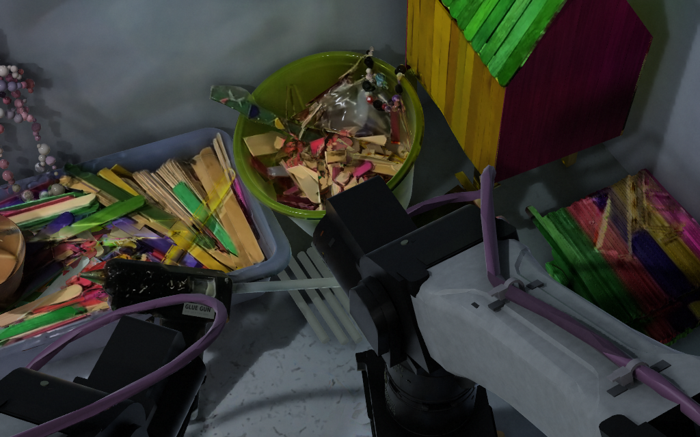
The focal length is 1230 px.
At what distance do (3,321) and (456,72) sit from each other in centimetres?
38.9

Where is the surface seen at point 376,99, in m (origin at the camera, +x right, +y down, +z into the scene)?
(0.021, -0.097, 1.000)

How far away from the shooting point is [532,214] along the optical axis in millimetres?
1004

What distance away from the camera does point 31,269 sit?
95.8 cm

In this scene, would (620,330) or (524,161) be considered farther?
(524,161)

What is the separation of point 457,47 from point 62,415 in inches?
16.90

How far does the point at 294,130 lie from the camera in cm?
99.7

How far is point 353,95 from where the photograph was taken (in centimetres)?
100.3

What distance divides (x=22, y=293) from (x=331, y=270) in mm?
310

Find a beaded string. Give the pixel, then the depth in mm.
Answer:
[12,87], 887 mm

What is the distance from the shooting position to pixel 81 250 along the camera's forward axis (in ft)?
3.224

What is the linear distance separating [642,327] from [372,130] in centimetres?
26.5

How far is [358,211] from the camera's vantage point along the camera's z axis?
724 millimetres

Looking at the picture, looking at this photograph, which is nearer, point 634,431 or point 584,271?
point 634,431

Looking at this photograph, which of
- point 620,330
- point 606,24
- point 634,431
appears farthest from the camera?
point 606,24

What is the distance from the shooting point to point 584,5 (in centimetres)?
80.5

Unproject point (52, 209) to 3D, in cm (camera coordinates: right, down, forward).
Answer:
(-23.7, -0.7, 98.1)

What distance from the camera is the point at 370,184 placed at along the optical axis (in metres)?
0.734
